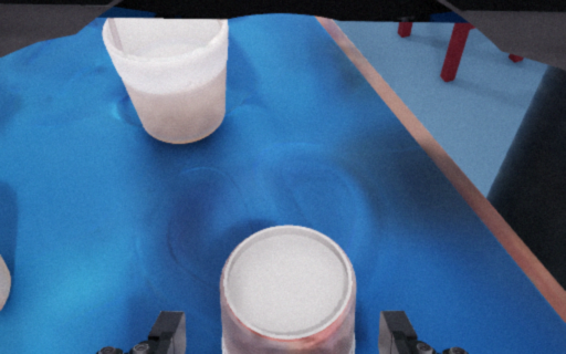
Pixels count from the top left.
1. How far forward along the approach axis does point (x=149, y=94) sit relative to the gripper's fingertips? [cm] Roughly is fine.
13 centimetres
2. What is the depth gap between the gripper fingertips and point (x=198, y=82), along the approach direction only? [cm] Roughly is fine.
13 centimetres
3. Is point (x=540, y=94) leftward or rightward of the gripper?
right
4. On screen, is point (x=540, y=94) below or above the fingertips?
above
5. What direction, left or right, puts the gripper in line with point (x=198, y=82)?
left
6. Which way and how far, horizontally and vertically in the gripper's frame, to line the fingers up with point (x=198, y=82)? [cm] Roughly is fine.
left by 5 centimetres; up by 8 centimetres
